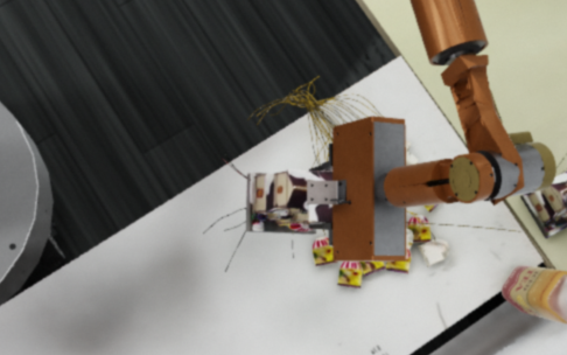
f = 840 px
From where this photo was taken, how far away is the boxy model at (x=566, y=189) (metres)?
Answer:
1.21
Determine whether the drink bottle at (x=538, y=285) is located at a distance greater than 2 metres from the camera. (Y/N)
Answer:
N
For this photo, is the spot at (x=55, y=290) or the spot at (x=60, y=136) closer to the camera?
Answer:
spot at (x=55, y=290)
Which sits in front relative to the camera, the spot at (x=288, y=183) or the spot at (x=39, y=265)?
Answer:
spot at (x=288, y=183)
